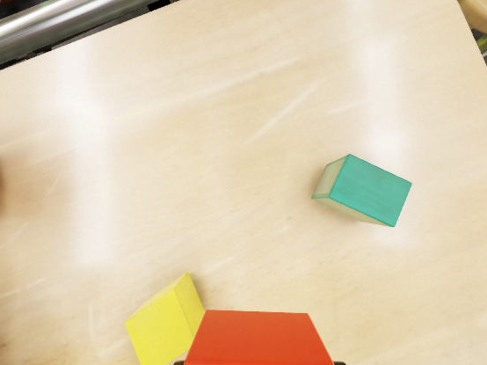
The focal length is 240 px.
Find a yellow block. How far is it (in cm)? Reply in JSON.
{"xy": [178, 326], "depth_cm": 13.2}
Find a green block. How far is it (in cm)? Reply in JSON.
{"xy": [342, 181], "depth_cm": 13.0}
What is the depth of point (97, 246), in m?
0.168
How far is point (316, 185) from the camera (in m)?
0.167
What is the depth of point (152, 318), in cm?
13.2
